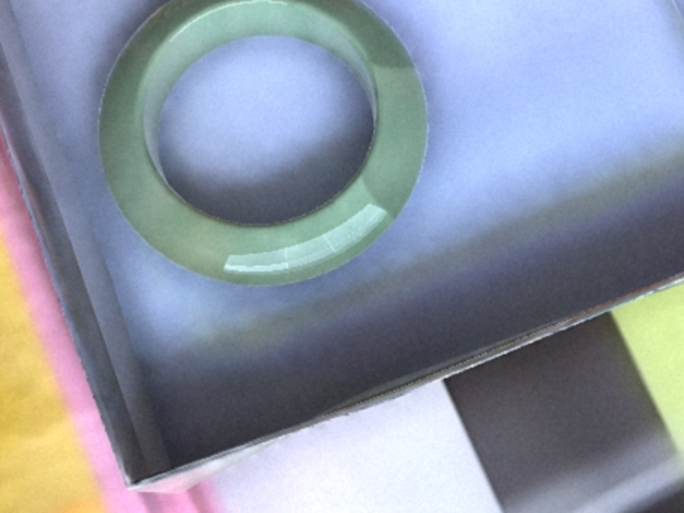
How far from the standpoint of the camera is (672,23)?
25.3cm

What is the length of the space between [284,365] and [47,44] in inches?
4.33

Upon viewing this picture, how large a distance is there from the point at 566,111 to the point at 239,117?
0.286 feet

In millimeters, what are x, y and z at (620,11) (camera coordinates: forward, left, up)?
(254, -76, 67)

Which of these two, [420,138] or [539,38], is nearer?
[420,138]

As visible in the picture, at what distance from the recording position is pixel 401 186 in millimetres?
229

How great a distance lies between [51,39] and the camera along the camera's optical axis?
25.6 cm

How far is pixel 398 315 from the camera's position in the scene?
23.7 cm

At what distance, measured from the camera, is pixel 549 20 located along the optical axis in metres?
0.25

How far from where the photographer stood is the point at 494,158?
24.5cm

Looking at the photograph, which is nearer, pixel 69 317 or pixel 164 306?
pixel 69 317

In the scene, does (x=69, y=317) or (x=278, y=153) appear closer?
(x=69, y=317)

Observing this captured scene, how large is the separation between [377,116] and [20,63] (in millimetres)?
96

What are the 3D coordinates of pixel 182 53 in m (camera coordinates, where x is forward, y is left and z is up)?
(0.242, 0.041, 0.053)

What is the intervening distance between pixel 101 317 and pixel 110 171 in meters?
0.04

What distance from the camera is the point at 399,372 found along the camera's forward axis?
234 millimetres

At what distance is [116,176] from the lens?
23.0cm
